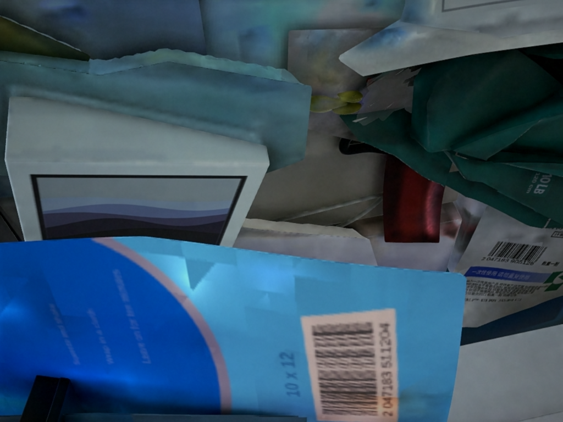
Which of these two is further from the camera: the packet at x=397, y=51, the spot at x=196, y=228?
The spot at x=196, y=228 is the farther one.
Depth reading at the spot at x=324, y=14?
Around 9.4 inches.
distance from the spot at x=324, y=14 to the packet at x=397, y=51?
1.7 inches
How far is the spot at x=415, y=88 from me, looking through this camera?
I'd estimate 10.1 inches.
